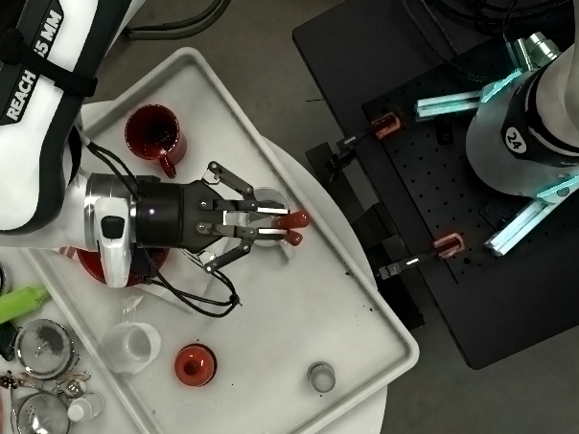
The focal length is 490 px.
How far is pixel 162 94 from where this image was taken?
85.8 cm

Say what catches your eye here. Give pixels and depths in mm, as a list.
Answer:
- red mug [167, 163]: 775 mm

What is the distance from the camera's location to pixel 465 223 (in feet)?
2.47

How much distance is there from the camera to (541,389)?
148.5cm

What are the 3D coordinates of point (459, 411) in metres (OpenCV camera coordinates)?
(0.496, 0.584, 1.474)

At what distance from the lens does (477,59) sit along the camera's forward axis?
31.19 inches

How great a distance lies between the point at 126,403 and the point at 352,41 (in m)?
0.69

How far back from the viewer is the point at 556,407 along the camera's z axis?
147.8 centimetres

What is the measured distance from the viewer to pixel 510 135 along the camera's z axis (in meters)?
0.62

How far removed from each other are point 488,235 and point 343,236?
21.1 cm

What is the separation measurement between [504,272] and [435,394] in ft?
2.84

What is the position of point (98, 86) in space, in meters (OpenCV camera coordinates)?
(-0.657, -0.440, 1.632)

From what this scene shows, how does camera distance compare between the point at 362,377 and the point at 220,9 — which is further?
the point at 362,377

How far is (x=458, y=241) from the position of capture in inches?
28.84

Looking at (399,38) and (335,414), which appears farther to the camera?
(399,38)

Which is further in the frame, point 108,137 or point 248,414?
point 108,137

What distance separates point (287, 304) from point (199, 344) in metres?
0.16

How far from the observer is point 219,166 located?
552 mm
